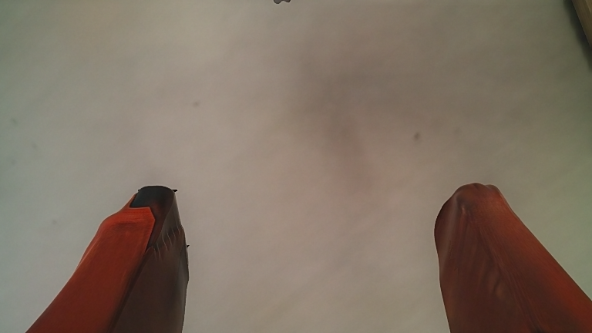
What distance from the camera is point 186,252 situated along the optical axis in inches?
3.55

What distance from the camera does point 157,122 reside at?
5.03 inches

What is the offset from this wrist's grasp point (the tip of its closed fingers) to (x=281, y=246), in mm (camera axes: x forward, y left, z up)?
(48, 7, -13)

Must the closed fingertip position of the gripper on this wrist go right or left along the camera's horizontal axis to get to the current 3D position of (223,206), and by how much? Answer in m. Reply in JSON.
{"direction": "left", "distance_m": 0.023}

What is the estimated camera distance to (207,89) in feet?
0.41

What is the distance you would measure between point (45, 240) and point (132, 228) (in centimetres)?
8.0

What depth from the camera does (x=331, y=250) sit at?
140 millimetres

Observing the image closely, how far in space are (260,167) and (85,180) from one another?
0.154 feet

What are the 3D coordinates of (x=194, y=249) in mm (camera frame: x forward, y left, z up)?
(140, 29, -23)

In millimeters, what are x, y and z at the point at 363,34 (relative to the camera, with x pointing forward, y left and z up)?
(121, -16, 32)

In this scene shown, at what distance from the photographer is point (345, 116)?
12.8 centimetres

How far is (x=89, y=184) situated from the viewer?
0.13m

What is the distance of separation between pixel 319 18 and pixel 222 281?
0.08 metres

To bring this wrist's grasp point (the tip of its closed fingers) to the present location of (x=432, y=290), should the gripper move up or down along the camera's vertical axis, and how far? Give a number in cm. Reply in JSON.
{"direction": "down", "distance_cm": 2.7}

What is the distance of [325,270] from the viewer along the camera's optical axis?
143mm

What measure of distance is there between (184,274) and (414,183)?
70 millimetres

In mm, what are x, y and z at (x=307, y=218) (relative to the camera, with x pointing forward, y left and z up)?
(137, -3, -14)

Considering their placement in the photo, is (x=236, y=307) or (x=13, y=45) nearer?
(x=13, y=45)

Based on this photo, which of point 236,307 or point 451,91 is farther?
point 236,307

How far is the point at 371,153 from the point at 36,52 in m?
0.09

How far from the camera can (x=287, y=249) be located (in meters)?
0.14

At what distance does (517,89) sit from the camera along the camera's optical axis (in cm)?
12.6

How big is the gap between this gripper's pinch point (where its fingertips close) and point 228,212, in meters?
0.05

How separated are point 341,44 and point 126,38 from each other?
0.05 metres
